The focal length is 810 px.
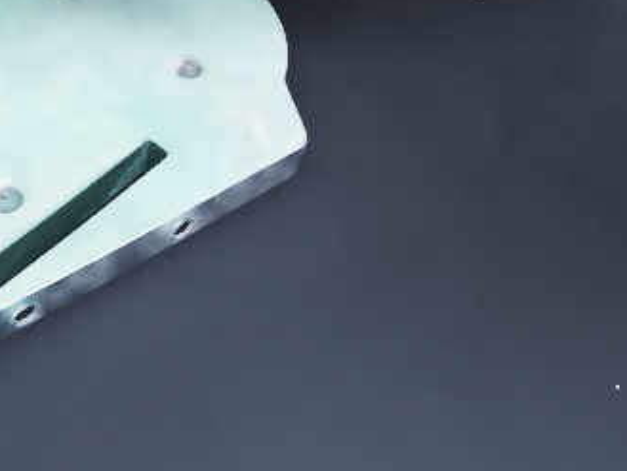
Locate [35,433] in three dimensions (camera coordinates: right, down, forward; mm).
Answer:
(-87, 62, 247)

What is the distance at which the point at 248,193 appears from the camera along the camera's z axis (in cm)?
31.9

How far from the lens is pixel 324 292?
31.1 centimetres

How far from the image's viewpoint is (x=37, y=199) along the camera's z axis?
27.3 cm

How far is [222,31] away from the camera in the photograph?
1.151ft

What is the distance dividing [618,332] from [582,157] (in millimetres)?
93

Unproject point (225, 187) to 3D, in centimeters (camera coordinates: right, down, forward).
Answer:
(-3.3, -1.8, 30.0)

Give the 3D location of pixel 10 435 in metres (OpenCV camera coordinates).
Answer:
(-0.095, 0.062, 0.245)

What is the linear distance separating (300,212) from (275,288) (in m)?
0.04

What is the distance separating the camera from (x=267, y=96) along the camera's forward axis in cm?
33.5

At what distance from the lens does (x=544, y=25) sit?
0.45m

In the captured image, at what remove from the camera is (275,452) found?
0.881ft

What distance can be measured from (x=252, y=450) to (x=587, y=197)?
0.20 metres

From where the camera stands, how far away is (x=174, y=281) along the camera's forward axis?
29.4 cm

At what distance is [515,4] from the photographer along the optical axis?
1.507 feet
